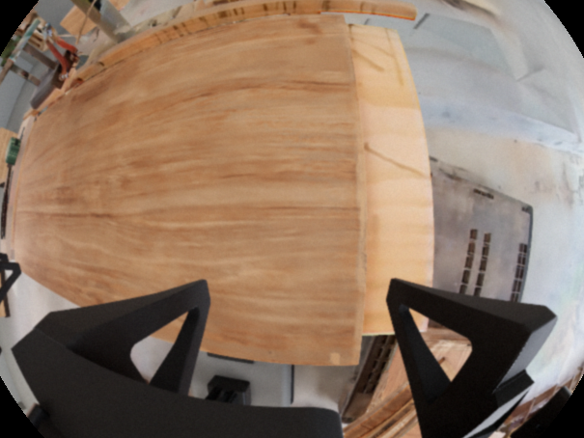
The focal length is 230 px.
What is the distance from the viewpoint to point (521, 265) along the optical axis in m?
0.722

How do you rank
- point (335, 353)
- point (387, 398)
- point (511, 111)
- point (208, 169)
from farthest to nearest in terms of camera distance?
point (511, 111) → point (387, 398) → point (208, 169) → point (335, 353)

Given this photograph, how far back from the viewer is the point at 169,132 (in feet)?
0.585

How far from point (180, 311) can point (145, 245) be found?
130mm

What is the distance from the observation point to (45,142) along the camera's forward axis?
0.219m

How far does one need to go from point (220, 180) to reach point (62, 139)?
315 millimetres

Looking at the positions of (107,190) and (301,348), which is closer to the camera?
(301,348)

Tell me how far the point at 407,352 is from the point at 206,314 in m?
0.093

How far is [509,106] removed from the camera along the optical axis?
2.947ft

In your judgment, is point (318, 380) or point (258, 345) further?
point (318, 380)

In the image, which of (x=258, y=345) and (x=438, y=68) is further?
(x=438, y=68)

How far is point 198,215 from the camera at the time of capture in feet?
0.548

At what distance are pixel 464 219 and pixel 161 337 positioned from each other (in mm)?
1041

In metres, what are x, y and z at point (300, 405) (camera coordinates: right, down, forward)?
(0.045, 0.949, 0.894)

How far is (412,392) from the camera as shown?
6.7cm

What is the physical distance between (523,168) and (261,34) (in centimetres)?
160.6

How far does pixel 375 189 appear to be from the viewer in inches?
6.62

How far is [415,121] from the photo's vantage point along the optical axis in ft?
0.555

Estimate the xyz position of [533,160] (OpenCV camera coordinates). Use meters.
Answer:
(1.564, -0.370, 0.851)

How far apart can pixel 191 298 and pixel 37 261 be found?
38.7 cm

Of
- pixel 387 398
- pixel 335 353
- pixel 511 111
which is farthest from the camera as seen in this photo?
pixel 511 111

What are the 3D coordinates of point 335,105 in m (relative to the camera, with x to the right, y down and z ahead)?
(0.034, -0.089, 0.163)

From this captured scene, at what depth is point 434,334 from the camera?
0.658 meters
